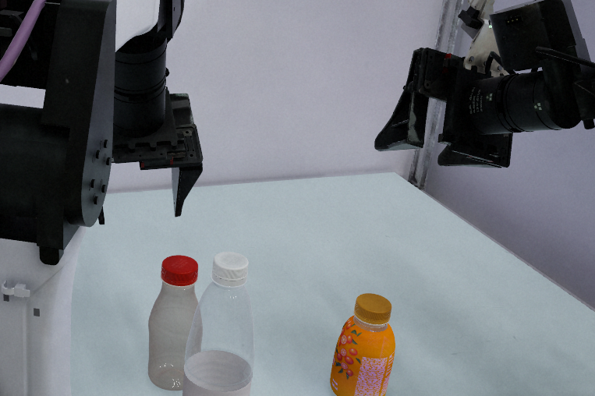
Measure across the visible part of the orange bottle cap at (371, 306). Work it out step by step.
Actual span ≈ 3.9 cm
Edges: (355, 303), (391, 311)
Apparent span = √((391 − 355)² + (311 − 303)²) = 37 px
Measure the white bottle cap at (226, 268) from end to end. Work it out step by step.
Actual span ≈ 3.2 cm
Edges: (212, 266), (247, 271)
Apparent span = √((247 − 212)² + (271 − 266)²) = 35 px
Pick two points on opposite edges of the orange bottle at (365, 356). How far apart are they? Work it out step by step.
Actual span ≈ 6.3 cm
Edges: (335, 350), (392, 363)
Apparent span = √((392 − 335)² + (363 − 350)²) = 58 px
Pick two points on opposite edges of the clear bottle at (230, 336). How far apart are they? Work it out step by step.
Actual span ≈ 5.9 cm
Edges: (189, 334), (254, 338)
Apparent span = √((254 − 189)² + (338 − 334)²) = 65 px
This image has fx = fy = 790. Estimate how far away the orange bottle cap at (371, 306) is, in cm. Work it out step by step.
Distance from the camera = focal length × actual span ÷ apparent span = 790 × 3.9 ÷ 37 = 83.3 cm
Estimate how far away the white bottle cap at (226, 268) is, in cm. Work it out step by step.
Distance from the camera = focal length × actual span ÷ apparent span = 790 × 3.2 ÷ 35 = 72.2 cm
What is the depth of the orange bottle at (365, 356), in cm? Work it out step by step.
Distance from the camera = focal length × actual span ÷ apparent span = 790 × 6.3 ÷ 58 = 85.8 cm
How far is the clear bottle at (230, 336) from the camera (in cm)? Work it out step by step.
Distance from the camera = focal length × actual span ÷ apparent span = 790 × 5.9 ÷ 65 = 71.7 cm
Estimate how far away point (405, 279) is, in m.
1.168
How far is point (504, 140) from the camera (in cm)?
86.4
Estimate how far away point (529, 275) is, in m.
1.214
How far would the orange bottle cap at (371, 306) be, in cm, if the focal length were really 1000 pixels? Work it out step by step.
Distance from the camera = focal length × actual span ÷ apparent span = 1000 × 3.9 ÷ 37 = 105.4 cm
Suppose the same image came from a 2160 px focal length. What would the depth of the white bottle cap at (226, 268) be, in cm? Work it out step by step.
Distance from the camera = focal length × actual span ÷ apparent span = 2160 × 3.2 ÷ 35 = 197.5 cm
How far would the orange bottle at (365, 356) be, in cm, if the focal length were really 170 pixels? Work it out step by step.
Distance from the camera = focal length × actual span ÷ apparent span = 170 × 6.3 ÷ 58 = 18.5 cm
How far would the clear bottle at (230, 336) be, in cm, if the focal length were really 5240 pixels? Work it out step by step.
Distance from the camera = focal length × actual span ÷ apparent span = 5240 × 5.9 ÷ 65 = 475.6 cm
